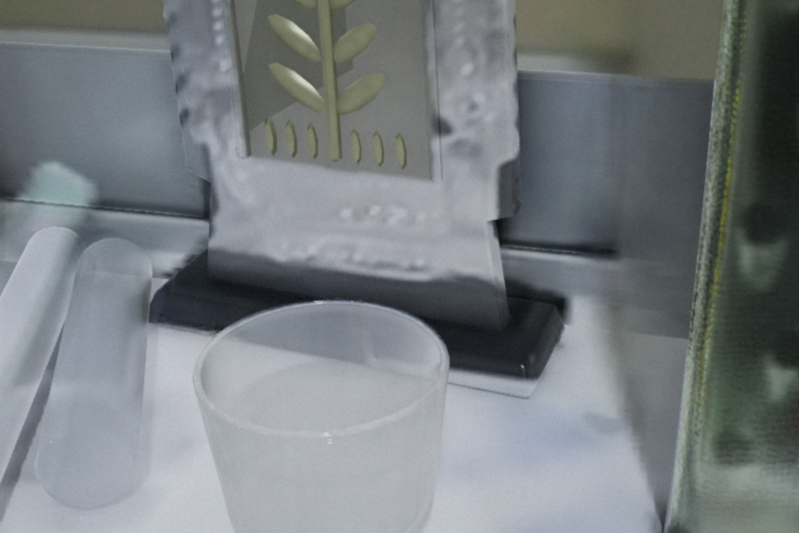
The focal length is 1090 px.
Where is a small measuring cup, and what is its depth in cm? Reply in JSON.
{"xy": [309, 415], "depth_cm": 19.9}
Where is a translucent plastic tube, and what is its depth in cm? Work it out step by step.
Location: (112, 317)
Edge pixels: (56, 363), (144, 382)
Span in the image = √((144 - 56)² + (382 - 363)²) = 90 px
Physical span ≈ 1.7 cm
Distance from the camera = focal length × physical span / span in the image = 1090 × 1.7 / 90 = 20.6 cm
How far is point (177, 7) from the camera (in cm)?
22.5
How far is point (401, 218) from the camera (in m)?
0.224
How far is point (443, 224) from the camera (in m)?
0.221
